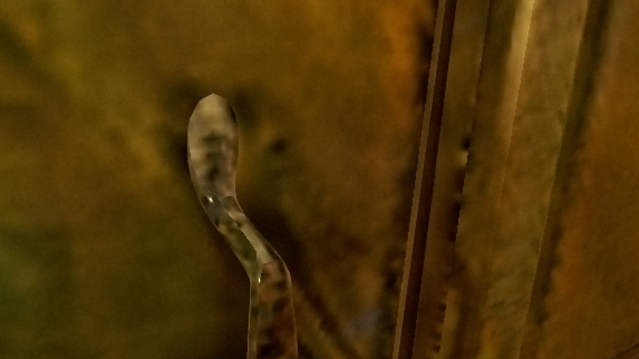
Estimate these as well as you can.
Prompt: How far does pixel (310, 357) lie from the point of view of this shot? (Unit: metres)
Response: I'd estimate 0.152 metres.

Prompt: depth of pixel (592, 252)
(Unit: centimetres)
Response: The camera is 28.3 centimetres from pixel (592, 252).

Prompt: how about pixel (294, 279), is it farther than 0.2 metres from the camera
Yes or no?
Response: no

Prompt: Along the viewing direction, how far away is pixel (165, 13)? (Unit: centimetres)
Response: I'd say 10.5 centimetres.

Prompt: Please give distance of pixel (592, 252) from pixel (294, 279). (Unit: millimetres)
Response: Best guess: 189 millimetres.

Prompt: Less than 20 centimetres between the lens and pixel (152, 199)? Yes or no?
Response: yes

